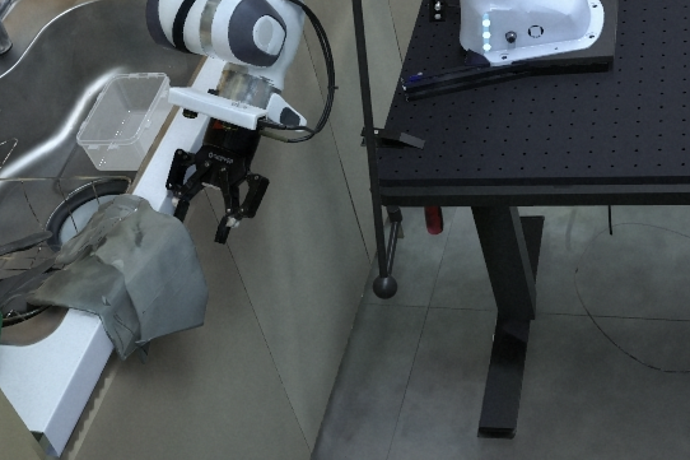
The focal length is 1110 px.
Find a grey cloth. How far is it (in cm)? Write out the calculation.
Pixel: (176, 303)
Endpoints: (91, 216), (201, 326)
Span in pixels = √((201 - 91)² + (326 - 216)²) = 156 px
Actual span ≈ 22.3 cm
Depth = focal length × actual span / span in pixels = 1110 × 22.3 / 156 = 158.7 cm
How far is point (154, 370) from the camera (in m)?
1.532
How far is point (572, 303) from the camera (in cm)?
229.1
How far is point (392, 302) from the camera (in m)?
2.428
